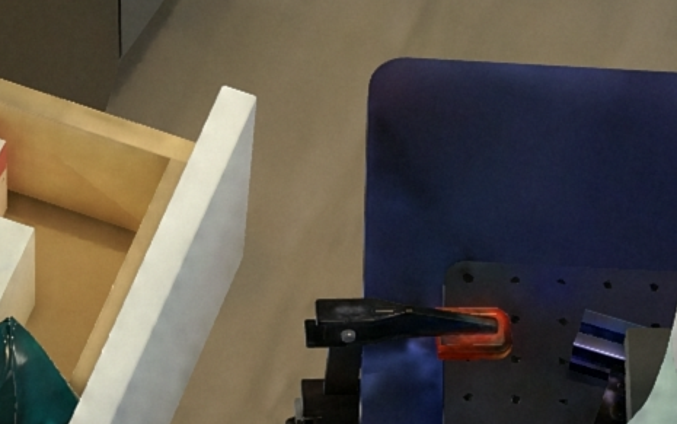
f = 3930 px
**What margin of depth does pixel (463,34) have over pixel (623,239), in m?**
About 1.00 metres further away.

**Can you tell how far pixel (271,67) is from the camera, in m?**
Roughly 3.14 metres.

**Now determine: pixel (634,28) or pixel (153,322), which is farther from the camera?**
It's pixel (634,28).

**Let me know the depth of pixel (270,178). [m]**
It's roughly 3.08 metres from the lens.

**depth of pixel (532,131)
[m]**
Roughly 2.21 metres.

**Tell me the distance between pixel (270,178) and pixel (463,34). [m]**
0.21 metres or so.

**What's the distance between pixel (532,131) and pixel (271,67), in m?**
About 0.95 metres apart.

